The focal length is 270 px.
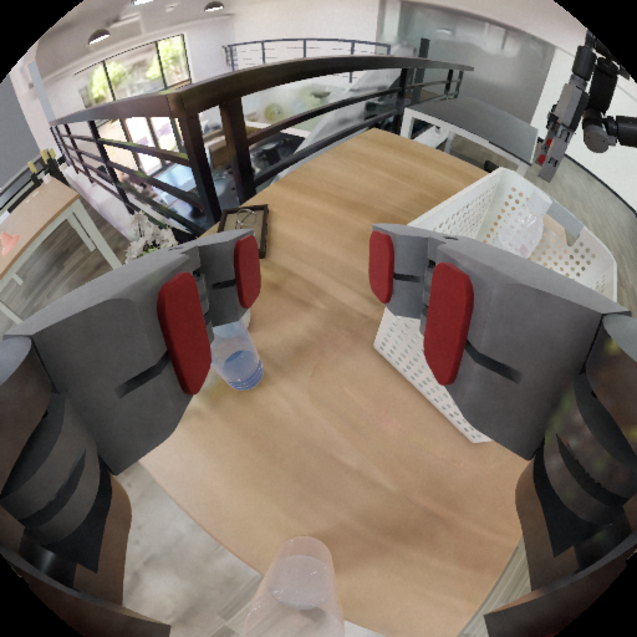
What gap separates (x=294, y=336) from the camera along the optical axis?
1.342 feet

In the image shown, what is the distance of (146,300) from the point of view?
4.8 cm

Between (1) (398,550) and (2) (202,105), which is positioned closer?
(1) (398,550)

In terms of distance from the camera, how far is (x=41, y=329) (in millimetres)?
29

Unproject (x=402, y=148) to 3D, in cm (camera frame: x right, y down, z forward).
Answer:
(28.5, -57.7, 77.2)

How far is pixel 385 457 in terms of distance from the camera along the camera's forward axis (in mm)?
318

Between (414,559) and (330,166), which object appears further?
(330,166)

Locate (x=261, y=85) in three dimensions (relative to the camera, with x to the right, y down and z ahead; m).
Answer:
(-0.174, -0.717, 0.609)

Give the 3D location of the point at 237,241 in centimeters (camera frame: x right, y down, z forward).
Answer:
(-3.4, -3.2, 10.7)

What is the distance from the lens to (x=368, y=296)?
44.8 centimetres

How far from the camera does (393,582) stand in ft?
0.73

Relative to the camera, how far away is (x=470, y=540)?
24.5cm

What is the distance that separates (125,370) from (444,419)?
1.286 ft

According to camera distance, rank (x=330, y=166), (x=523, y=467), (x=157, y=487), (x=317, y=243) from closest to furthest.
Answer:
1. (x=523, y=467)
2. (x=317, y=243)
3. (x=330, y=166)
4. (x=157, y=487)

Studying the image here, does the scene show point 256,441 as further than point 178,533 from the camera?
No

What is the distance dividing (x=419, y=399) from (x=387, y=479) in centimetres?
12.1

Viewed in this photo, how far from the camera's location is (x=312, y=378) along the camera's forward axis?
37.5cm

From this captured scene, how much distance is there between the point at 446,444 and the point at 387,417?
0.314 feet

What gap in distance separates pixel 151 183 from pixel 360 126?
1.11m

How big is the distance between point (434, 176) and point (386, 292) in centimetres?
76.8

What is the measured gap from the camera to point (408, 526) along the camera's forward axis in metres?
0.27

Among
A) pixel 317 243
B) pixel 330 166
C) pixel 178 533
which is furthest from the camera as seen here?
pixel 178 533

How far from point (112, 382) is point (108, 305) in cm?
1.5
